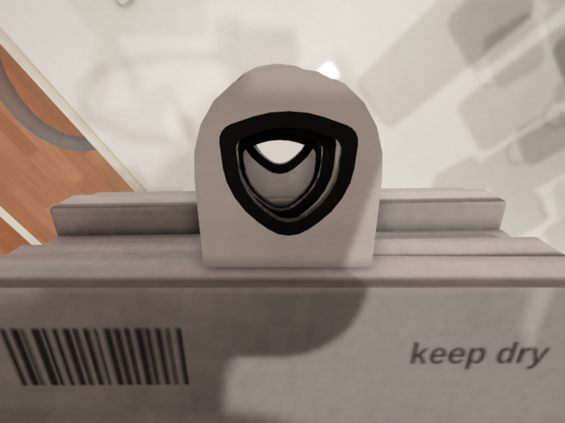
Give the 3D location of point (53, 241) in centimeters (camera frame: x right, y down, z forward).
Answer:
(-4.3, 0.6, 6.3)

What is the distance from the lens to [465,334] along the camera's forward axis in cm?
4.3

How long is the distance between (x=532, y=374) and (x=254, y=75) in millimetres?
55

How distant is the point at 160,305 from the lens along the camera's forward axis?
4.1 centimetres

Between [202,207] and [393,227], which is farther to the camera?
[393,227]

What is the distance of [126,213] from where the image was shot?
0.209ft

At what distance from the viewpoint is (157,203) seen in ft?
0.212

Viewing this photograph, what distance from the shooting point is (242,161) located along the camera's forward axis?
5.6 centimetres

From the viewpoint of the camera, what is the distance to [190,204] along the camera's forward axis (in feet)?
0.208

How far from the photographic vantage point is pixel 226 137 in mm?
38

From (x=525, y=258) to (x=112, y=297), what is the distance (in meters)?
0.057

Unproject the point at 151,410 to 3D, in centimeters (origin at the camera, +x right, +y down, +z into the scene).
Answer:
(-1.9, 2.9, 4.8)

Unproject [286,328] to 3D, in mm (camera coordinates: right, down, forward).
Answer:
(1, 15, 42)

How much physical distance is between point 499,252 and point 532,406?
0.93 inches

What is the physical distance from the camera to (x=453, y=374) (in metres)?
0.045

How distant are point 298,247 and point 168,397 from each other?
1.15 inches

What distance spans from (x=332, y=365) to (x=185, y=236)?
0.119 feet

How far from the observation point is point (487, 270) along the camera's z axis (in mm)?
43

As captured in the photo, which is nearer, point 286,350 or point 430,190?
point 286,350

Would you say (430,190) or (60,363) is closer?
(60,363)

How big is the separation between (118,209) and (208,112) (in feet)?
0.121
